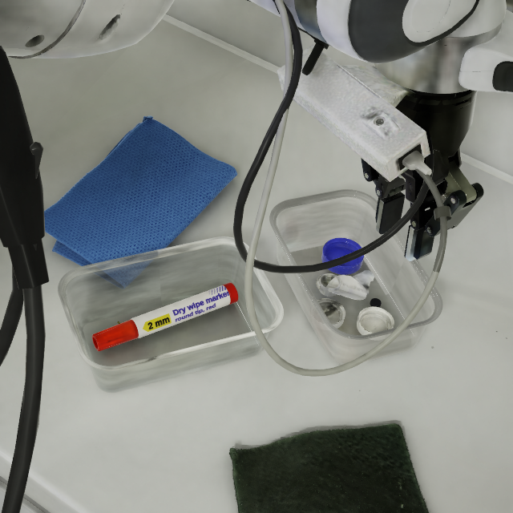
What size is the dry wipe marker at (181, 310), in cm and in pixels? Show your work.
True span: about 9.8 cm
Endpoints: (137, 327), (237, 290)
Apparent span = sqrt((237 - 137)^2 + (327 - 290)^2) = 107 px
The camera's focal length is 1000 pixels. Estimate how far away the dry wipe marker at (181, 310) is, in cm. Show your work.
Depth = focal length * true span / apparent span = 1000 * 9.8 / 107 = 91.6 cm
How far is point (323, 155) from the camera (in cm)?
107.0
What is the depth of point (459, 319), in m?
0.917
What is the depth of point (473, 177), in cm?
106.5
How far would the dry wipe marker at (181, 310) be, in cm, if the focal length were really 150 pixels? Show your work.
Depth = focal length * true span / apparent span = 150 * 9.8 / 107 = 13.7 cm
